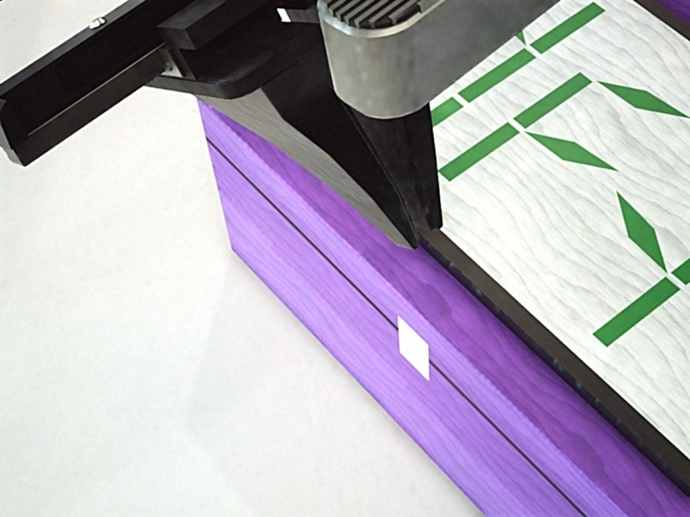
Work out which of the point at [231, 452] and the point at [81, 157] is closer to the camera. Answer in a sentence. Of the point at [231, 452] and the point at [81, 157], the shallower in depth is the point at [231, 452].
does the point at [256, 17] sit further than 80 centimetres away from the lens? no
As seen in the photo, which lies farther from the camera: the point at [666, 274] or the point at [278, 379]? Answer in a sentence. Between the point at [278, 379] and the point at [666, 274], the one that lies farther from the camera is the point at [278, 379].
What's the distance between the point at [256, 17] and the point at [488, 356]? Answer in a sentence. The real-world distance between the point at [256, 17] and the point at [488, 356] is approximately 12.2 centimetres.
